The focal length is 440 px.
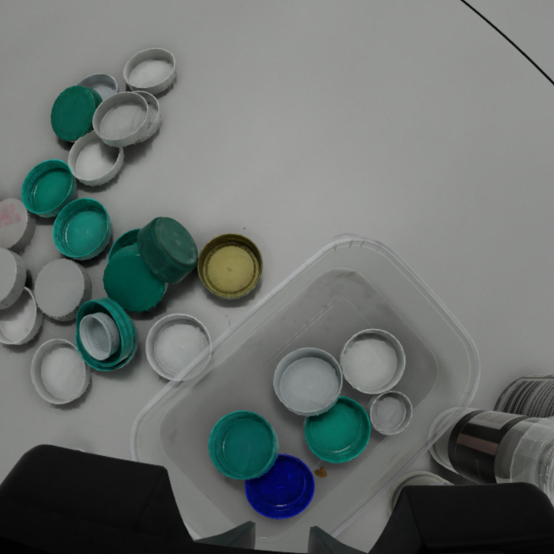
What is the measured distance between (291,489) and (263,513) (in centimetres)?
2.4

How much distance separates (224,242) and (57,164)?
0.452 ft

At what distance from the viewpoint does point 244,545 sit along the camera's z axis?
4.21 inches

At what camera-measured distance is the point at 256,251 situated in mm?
271

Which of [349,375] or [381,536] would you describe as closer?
[381,536]

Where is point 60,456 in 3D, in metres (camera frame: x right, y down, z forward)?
(-0.027, 0.021, 0.046)

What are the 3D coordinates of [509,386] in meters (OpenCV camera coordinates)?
(0.160, 0.074, 0.265)

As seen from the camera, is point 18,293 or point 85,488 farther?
point 18,293

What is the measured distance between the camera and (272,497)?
9.60 inches

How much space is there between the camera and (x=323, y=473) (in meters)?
0.248

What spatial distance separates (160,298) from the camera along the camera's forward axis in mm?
256

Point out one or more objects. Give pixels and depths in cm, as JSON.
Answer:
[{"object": "gold cap", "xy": [233, 256], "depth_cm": 27.7}, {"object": "teal cap", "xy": [231, 450], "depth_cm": 24.5}, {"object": "white cap", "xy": [51, 370], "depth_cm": 25.7}, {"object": "dark green cap", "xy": [178, 249], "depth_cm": 25.1}]

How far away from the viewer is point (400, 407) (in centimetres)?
25.8

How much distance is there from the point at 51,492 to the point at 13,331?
0.271 m

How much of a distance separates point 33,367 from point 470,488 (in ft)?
0.898

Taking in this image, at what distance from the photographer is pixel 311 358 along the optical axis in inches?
10.31

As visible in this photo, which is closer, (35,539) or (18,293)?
(35,539)

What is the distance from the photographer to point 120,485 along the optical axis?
4.3cm
